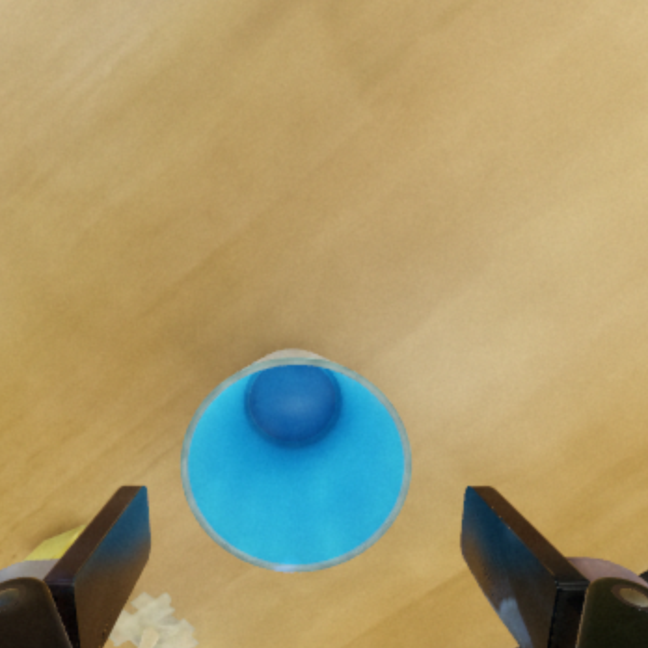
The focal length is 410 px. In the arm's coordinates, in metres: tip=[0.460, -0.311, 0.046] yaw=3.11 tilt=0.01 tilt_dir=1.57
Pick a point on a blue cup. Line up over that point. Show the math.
Blue cup: at (295, 425)
Spot straight below the gripper: (296, 403)
Error right in the image ~ -0.001 m
Error up in the image ~ -0.012 m
Image right, in the arm's axes = (cos(yaw), sin(yaw)) = (cos(3.11), sin(3.11)) = (-1.000, 0.032)
Image up, in the arm's axes = (-sin(yaw), cos(yaw)) = (-0.032, -1.000)
Move = error right * image right + error up * image up = -0.001 * (-1.000, 0.032) + (-0.012) * (-0.032, -1.000) = (0.001, 0.012) m
New position = tip + move = (0.460, -0.311) + (0.001, 0.012) = (0.461, -0.299) m
Distance to move = sqrt(0.001**2 + 0.012**2) = 0.012 m
Already lined up (within 0.02 m)? 0.012 < 0.02, so yes
